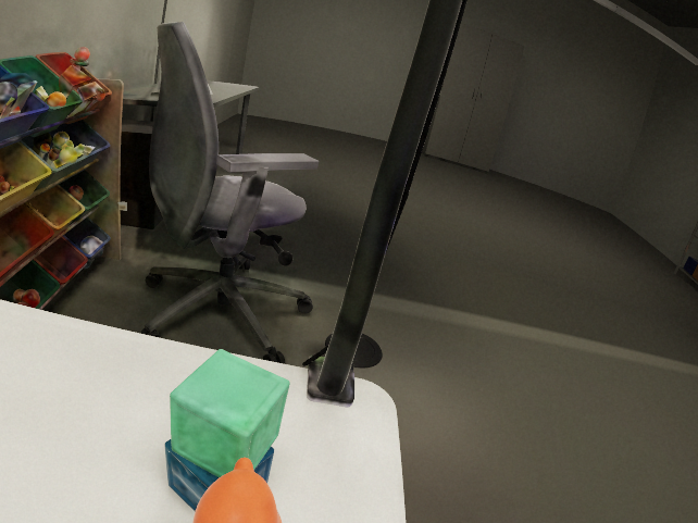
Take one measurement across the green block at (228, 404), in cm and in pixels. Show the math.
True size ≈ 7.4 cm
Endpoints: (200, 466), (248, 362)
Size in pixels = sqrt((248 - 200)^2 + (466 - 362)^2) = 115 px
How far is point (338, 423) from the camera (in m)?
0.39
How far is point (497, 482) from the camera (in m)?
1.09
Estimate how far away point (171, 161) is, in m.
1.14
